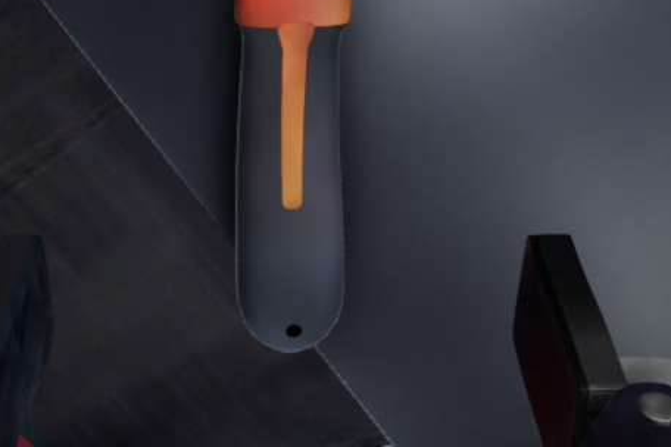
- Cam view up-or-down from the tool axis for the adjustable wrench at (x=292, y=11): up
- pixel (x=512, y=288) L/R of the fingertips: right
- pixel (x=428, y=169) lateral offset from the jaws: right: 3.4 cm
